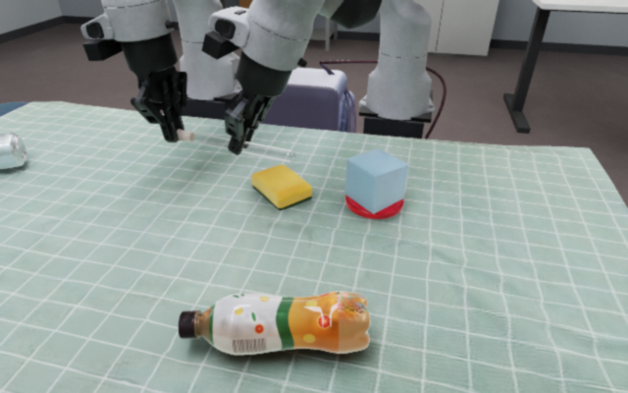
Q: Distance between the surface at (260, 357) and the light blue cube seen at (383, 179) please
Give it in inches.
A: 12.7 inches
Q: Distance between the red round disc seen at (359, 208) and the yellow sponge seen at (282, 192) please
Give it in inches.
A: 5.1 inches
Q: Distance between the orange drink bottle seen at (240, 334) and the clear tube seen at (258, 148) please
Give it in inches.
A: 12.8 inches
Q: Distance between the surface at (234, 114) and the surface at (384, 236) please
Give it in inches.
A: 11.2 inches
